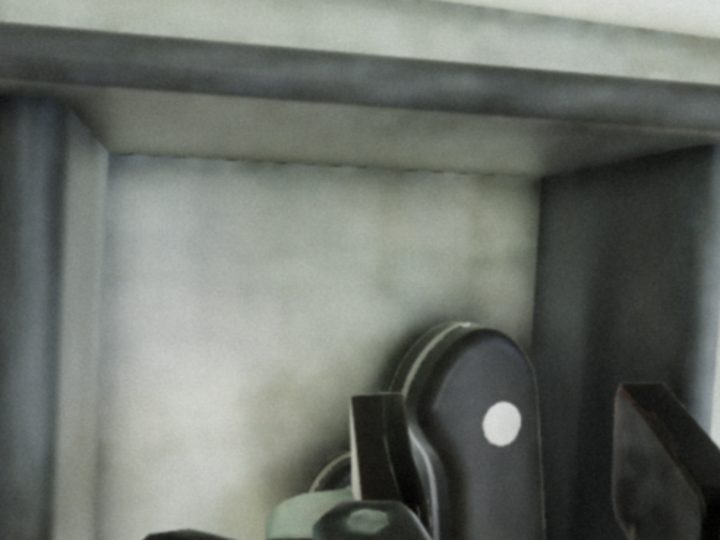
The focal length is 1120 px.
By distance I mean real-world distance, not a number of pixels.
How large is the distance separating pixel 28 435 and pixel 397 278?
7.5cm

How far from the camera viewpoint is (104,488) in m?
0.19

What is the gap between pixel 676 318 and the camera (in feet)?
0.60

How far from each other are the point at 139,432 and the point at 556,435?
0.07 meters

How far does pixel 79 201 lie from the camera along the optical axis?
0.17m

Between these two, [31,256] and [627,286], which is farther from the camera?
[627,286]

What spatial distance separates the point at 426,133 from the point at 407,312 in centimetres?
4.3

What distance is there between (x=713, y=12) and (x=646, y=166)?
0.03m

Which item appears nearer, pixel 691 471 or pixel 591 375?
pixel 691 471

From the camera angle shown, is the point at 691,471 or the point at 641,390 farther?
the point at 641,390

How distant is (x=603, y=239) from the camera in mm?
197

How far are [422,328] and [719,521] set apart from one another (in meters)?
0.08

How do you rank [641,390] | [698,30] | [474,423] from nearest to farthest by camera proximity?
[641,390] < [474,423] < [698,30]

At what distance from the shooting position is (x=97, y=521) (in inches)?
7.54

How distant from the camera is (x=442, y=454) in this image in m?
0.19

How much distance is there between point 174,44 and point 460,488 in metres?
0.09

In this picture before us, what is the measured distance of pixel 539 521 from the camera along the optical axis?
19.6 cm

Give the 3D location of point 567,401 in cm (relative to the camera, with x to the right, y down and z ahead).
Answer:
(3.8, 2.4, 20.4)

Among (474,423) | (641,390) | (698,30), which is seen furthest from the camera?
(698,30)

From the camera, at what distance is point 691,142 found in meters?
0.18

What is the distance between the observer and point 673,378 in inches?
7.26

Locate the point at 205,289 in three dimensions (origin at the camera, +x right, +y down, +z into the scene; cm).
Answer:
(-2.7, 0.3, 19.4)

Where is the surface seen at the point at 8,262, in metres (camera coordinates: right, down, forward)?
(-0.047, -0.001, 0.150)
